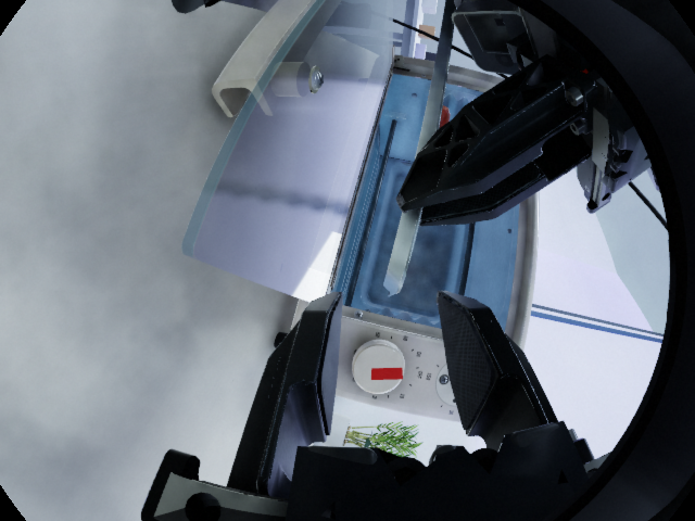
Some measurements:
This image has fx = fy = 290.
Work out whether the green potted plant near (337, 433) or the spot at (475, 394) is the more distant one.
The green potted plant near (337, 433).
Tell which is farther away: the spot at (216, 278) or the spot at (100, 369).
The spot at (216, 278) sits farther back.
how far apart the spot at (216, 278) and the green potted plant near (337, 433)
It comes to 551 mm.
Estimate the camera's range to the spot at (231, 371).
About 151 mm.
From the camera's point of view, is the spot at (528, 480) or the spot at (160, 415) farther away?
the spot at (160, 415)
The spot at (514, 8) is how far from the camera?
That's 70 mm.
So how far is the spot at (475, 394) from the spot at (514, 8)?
Roughly 143 mm in a straight line.
